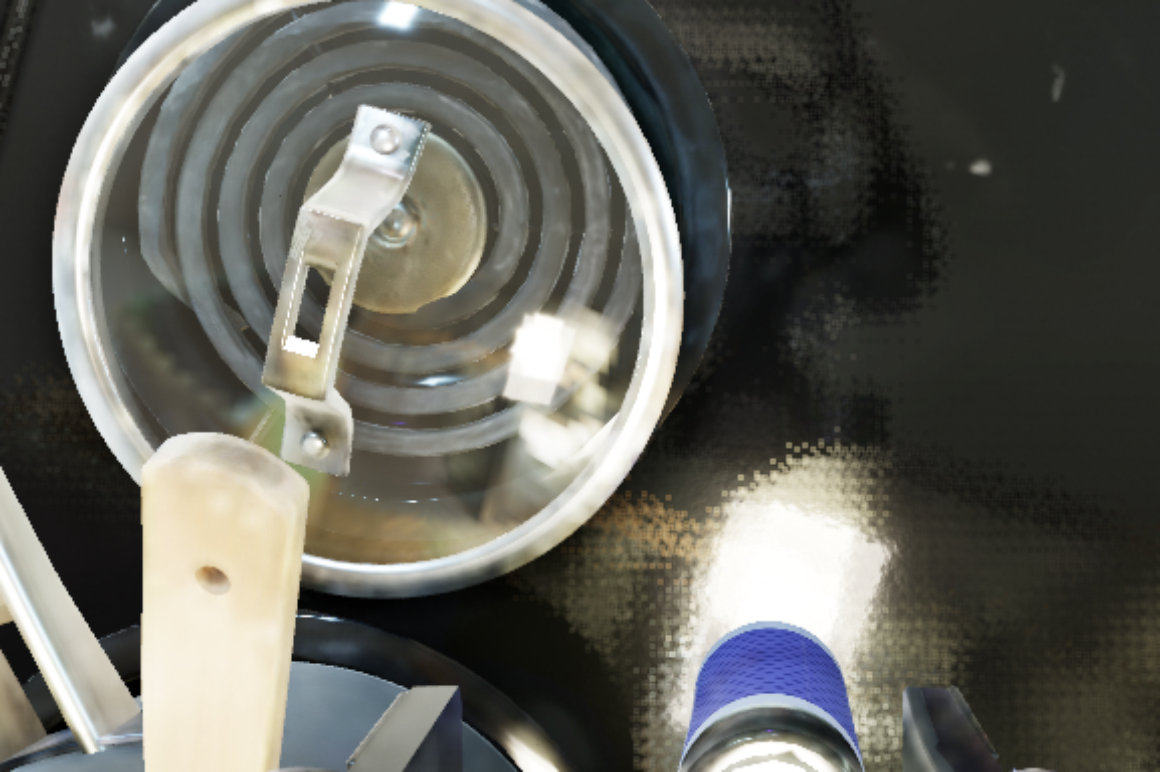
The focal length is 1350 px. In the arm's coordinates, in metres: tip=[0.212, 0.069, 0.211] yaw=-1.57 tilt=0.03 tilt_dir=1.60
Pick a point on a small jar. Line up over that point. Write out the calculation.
Small jar: pixel (803, 676)
Spot straight below the gripper: (729, 507)
Gap right in the picture ≈ 0.020 m
Gap up in the picture ≈ -0.034 m
Picture right, in the arm's axes = (cos(yaw), sin(yaw)) = (cos(-1.57), sin(-1.57)) = (0.001, -1.000)
Picture up, in the arm's axes = (-sin(yaw), cos(yaw)) = (1.000, 0.001)
Move = gap right · picture right + gap up · picture up = 0.020 · (0.001, -1.000) + (-0.034) · (1.000, 0.001) = (-0.034, -0.020) m
Goal = tip + move = (0.212, 0.069) + (-0.034, -0.020) = (0.178, 0.049) m
Distance to move = √((-0.034)² + (-0.020)²) = 0.039 m
Lined up to begin with (within 0.02 m)? 0.039 ≥ 0.02, so no
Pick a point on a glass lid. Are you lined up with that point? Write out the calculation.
Glass lid: pixel (445, 340)
Spot straight below the gripper: (729, 507)
Gap right in the picture ≈ -0.076 m
Gap up in the picture ≈ 0.049 m
Picture right, in the arm's axes = (cos(yaw), sin(yaw)) = (cos(-1.57), sin(-1.57)) = (0.001, -1.000)
Picture up, in the arm's axes = (-sin(yaw), cos(yaw)) = (1.000, 0.001)
Move = gap right · picture right + gap up · picture up = -0.076 · (0.001, -1.000) + 0.049 · (1.000, 0.001) = (0.049, 0.076) m
Goal = tip + move = (0.212, 0.069) + (0.049, 0.076) = (0.261, 0.145) m
Distance to move = √(0.049² + 0.076²) = 0.090 m
Lined up (within 0.02 m)? 0.090 ≥ 0.02, so no
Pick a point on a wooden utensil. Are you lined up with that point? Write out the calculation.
Wooden utensil: pixel (198, 604)
Spot straight below the gripper: (729, 507)
Gap right in the picture ≈ -0.082 m
Gap up in the picture ≈ 0.010 m (measured parallel to the ground, though from here the point appears below the landing spot)
Picture right, in the arm's axes = (cos(yaw), sin(yaw)) = (cos(-1.57), sin(-1.57)) = (0.001, -1.000)
Picture up, in the arm's axes = (-sin(yaw), cos(yaw)) = (1.000, 0.001)
Move = gap right · picture right + gap up · picture up = -0.082 · (0.001, -1.000) + 0.010 · (1.000, 0.001) = (0.010, 0.082) m
Goal = tip + move = (0.212, 0.069) + (0.010, 0.082) = (0.222, 0.151) m
Distance to move = √(0.010² + 0.082²) = 0.083 m
Lined up (within 0.02 m)? 0.083 ≥ 0.02, so no
